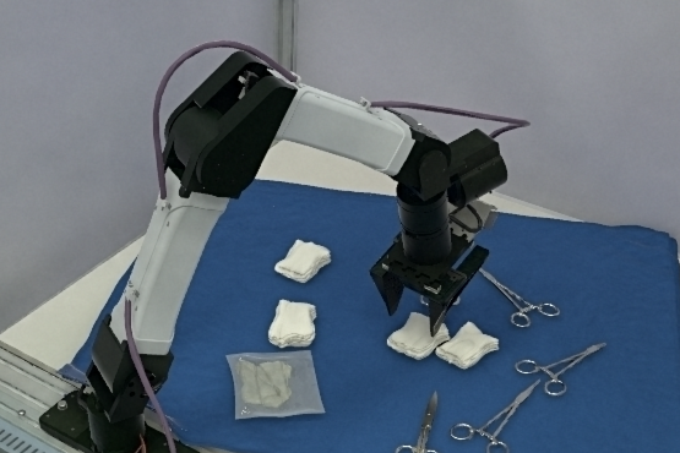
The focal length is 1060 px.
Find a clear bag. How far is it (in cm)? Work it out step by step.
Pixel: (270, 382)
Endpoints: (234, 388), (316, 379)
Size in the image = sqrt((316 - 234)^2 + (388 - 379)^2) = 82 px
True size ≈ 10.4 cm
Distance = focal length * true size / size in the image = 1060 * 10.4 / 82 = 134.4 cm
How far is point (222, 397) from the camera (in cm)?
130.3
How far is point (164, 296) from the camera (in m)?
1.108
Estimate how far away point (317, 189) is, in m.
1.676
